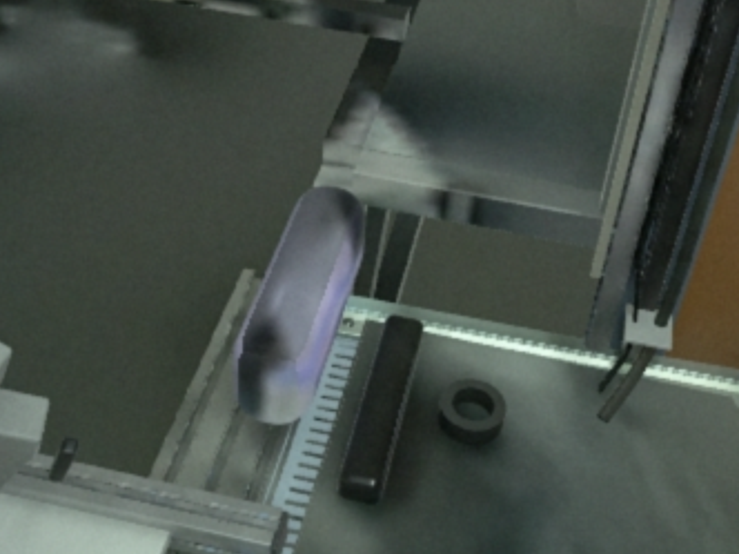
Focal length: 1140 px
(1) From the camera, how far is the lilac pouch at (306,279)?
Solution: It's 83.8 centimetres away.
(2) From where the camera is, is the black bar at (368,466) the more distant one compared to the point at (368,337)?
Solution: no
(3) From where this photo was taken, how far away is the point at (646,414)?
Solution: Somewhere near 88.6 centimetres.
(4) Based on this photo, what's the distance between the black bar at (368,466) and the lilac pouch at (306,279)?
Solution: The distance is about 14.2 centimetres.
(5) Looking at this photo, what's the depth of the point at (241,352)?
Solution: About 80.0 centimetres.
